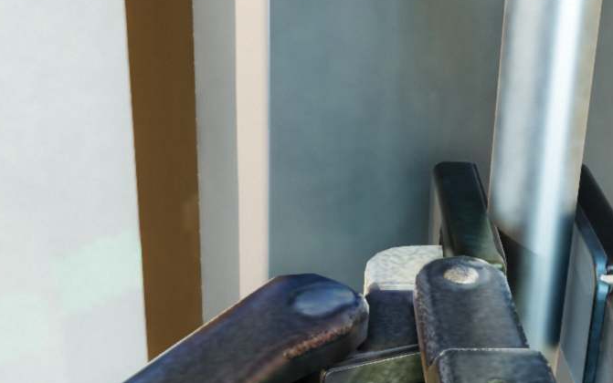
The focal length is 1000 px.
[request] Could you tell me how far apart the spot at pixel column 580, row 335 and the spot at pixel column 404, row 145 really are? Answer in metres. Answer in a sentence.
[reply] The distance of the spot at pixel column 580, row 335 from the spot at pixel column 404, row 145 is about 0.043 m.
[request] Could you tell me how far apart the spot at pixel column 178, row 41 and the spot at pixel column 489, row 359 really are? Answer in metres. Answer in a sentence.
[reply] The distance of the spot at pixel column 178, row 41 from the spot at pixel column 489, row 359 is about 0.397 m.
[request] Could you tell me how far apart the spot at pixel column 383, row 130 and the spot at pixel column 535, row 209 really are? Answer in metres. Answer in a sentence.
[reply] The distance of the spot at pixel column 383, row 130 from the spot at pixel column 535, row 209 is about 0.032 m.
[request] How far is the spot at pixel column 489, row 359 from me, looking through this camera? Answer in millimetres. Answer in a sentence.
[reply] The z-distance from the camera to the spot at pixel column 489, row 359 is 102 mm.
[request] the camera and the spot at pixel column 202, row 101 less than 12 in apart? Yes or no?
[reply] yes
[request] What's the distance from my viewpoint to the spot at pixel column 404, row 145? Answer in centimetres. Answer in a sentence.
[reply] The range from the camera to the spot at pixel column 404, row 145 is 16.5 cm.
